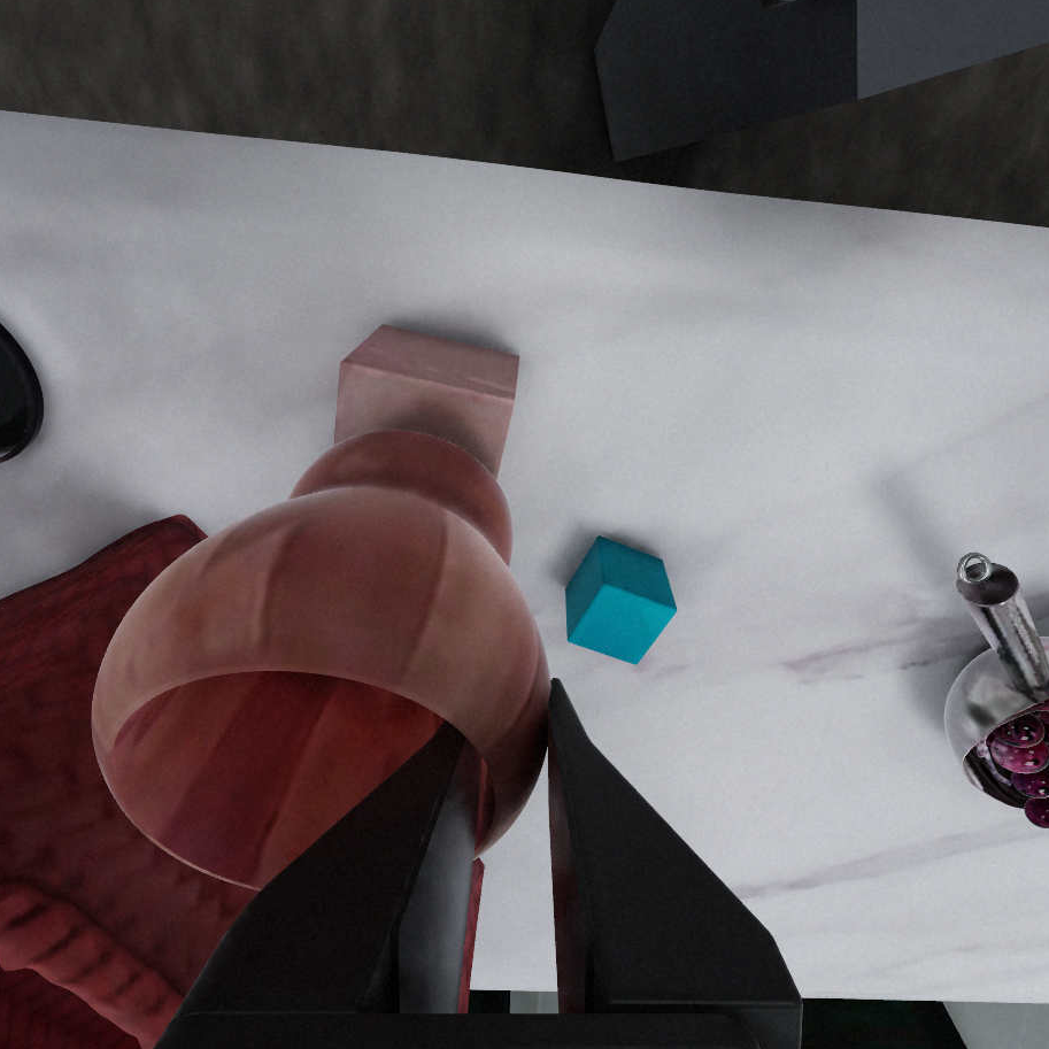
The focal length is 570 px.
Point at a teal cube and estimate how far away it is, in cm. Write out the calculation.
Position in the image: (639, 604)
Edges: (600, 652), (639, 550)
Apparent span = √((639 − 600)² + (652 − 550)²) = 109 px
Physical span ≈ 5.5 cm
Depth = focal length × physical span / apparent span = 570 × 5.5 / 109 = 28.8 cm
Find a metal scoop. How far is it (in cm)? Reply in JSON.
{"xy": [1013, 654], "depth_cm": 24.8}
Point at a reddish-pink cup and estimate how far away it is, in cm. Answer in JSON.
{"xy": [225, 731], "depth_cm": 14.1}
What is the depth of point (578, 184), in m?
0.24
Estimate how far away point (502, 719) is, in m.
0.11
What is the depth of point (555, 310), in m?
0.24
